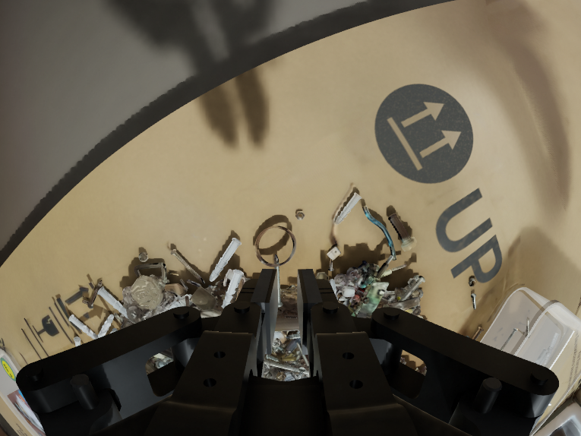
Q1. Estimate depth: the white wall plug seen at (239, 273). Give it in m. Answer in JSON.
A1. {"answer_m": 0.19}

Q2. Where along the depth axis is the surface at (384, 175), counting from the camera? Give it in m. Answer in JSON.
A2. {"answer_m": 0.19}

Q3. Is the surface at (98, 276) set back farther from the camera than the surface at (403, 30)? Answer in JSON.
A3. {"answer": true}

Q4. Are the camera and the surface at (149, 250) separated by more than 0.14 m? Answer in JSON.
A4. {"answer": true}

Q5. The surface at (379, 121) — depth? Give it in m. Answer in JSON.
A5. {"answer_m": 0.18}

Q6. Say the depth of the thick bolt seen at (410, 241). Give it in m. Answer in JSON.
A6. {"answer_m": 0.18}

Q7. distance camera the surface at (544, 178)
Give it in m. Answer in JSON.
A7. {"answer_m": 0.18}

